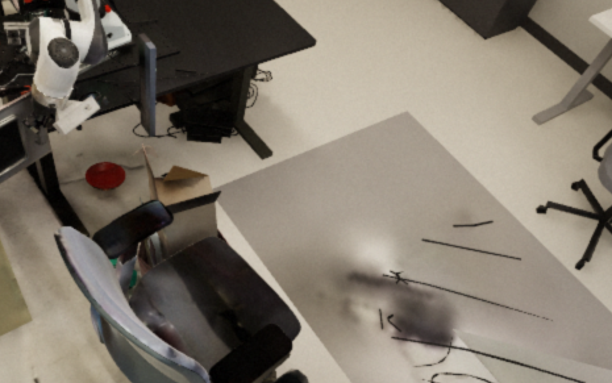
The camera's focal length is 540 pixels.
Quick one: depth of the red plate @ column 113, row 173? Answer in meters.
2.53
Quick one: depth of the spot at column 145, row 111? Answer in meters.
1.89
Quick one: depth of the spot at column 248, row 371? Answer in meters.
1.33
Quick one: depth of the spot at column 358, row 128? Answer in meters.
3.16
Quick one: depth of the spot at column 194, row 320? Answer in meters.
1.67
